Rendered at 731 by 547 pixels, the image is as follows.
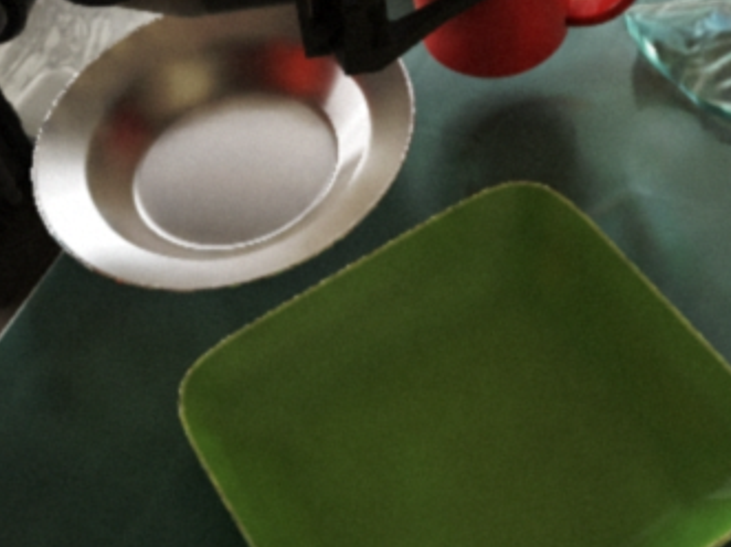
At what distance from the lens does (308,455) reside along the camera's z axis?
62.9 centimetres

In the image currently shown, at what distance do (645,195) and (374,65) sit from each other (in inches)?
6.10

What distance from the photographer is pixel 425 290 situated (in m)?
0.657

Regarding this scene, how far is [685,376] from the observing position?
0.597 metres

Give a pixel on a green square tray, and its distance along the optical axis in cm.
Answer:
(537, 446), 61.1 cm

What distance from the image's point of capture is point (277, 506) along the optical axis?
0.605 metres

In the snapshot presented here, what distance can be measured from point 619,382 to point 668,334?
3.5 cm

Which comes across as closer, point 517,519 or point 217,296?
point 517,519

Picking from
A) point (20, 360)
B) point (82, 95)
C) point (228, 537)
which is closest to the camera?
point (228, 537)

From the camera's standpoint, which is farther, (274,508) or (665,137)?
(665,137)

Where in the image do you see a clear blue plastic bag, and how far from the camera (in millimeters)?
(712, 51), 712 millimeters

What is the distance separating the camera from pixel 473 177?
714 mm

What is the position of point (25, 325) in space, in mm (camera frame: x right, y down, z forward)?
(-177, 27, 709)

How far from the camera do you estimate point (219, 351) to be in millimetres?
629

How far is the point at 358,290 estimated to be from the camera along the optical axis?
0.647 metres

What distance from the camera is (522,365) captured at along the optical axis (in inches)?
25.08

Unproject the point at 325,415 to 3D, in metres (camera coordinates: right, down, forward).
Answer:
(-0.019, 0.067, 0.640)

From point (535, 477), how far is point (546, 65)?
25.7 centimetres

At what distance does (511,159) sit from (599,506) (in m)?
0.207
